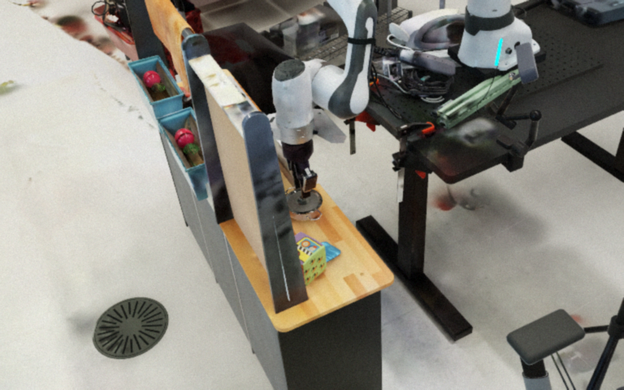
farther one between the red toy at 180,136 and the spot at 560,189 ... spot at 560,189
farther one between the spot at 353,45 and the spot at 196,136 ... spot at 196,136
farther one between the spot at 582,49 and the spot at 383,252 ... spot at 383,252
farther one between the spot at 116,326 and the spot at 487,60 ... spot at 116,326
